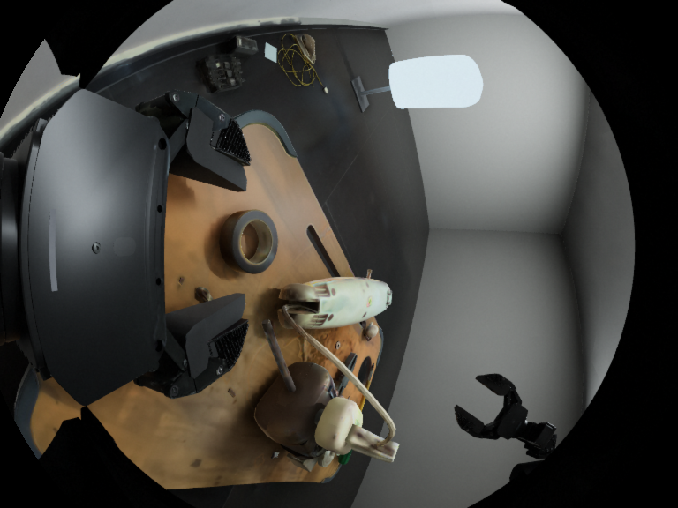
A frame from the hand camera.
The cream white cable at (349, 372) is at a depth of 16.6 centimetres.
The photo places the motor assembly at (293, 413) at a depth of 20.2 centimetres.
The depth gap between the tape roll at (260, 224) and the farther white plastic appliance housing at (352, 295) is 10.6 centimetres.
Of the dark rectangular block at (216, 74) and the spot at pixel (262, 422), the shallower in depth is the spot at pixel (262, 422).
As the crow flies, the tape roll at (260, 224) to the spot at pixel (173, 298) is 10.1 centimetres.
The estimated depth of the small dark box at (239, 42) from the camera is 60.3 centimetres.
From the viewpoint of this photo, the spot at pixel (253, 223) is 22.2 centimetres away.
